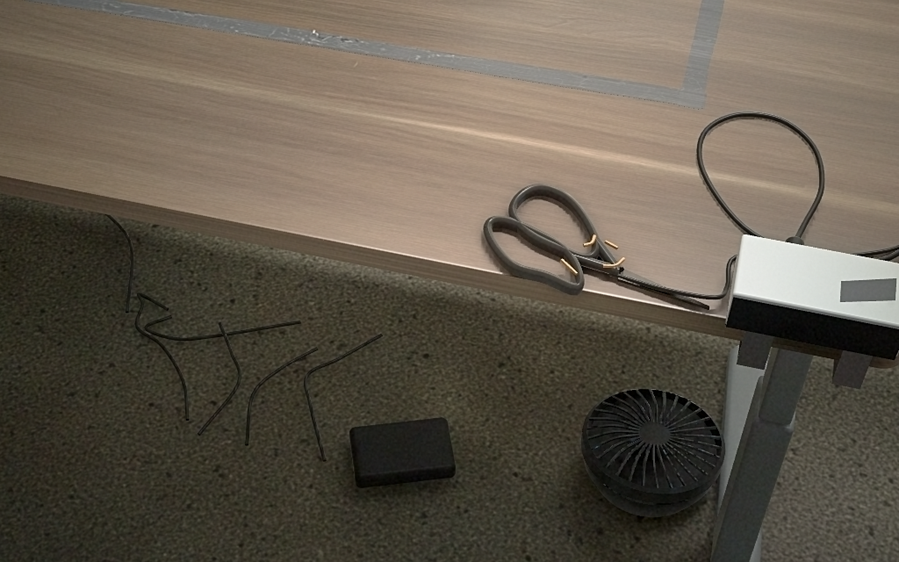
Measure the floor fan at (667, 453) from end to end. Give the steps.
Physical size ≈ 20.7 cm
Endpoints: (582, 453), (724, 453)
Size in pixels = 724 - 582 = 142 px
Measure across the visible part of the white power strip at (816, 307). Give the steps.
Physical size ≈ 8.2 cm
Endpoints: (810, 343), (827, 250)
Size in pixels = √((827 - 810)² + (343 - 250)²) = 95 px
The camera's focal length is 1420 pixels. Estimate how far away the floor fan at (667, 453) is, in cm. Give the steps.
Depth = focal length × physical size / size in pixels = 1420 × 20.7 / 142 = 207.0 cm
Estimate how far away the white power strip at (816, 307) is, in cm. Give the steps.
Depth = focal length × physical size / size in pixels = 1420 × 8.2 / 95 = 122.6 cm
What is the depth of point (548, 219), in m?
1.272
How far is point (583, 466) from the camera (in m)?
2.124
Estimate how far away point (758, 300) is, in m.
1.158
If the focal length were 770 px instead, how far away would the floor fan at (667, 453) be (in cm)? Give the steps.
Depth = focal length × physical size / size in pixels = 770 × 20.7 / 142 = 112.2 cm
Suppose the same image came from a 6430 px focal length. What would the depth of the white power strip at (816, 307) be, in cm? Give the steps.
Depth = focal length × physical size / size in pixels = 6430 × 8.2 / 95 = 555.0 cm
